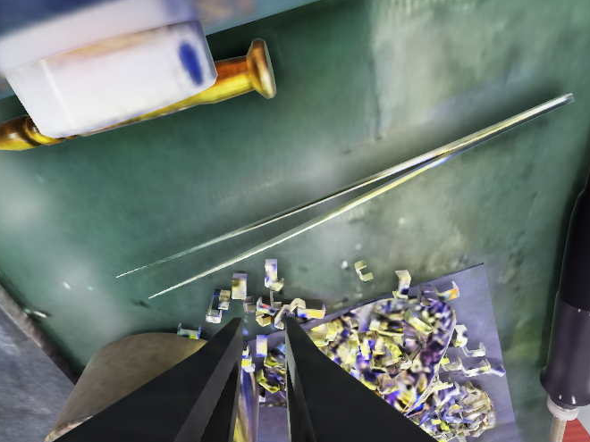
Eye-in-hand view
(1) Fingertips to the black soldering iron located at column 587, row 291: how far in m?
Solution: 0.136
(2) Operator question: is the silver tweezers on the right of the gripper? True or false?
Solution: True
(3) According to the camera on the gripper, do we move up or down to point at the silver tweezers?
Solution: up
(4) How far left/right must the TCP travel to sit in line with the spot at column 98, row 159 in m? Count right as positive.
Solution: -0.063
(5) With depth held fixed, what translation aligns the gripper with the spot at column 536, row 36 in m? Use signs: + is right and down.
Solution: 0.086, -0.099
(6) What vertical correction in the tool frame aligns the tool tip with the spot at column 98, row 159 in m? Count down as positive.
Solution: -0.059
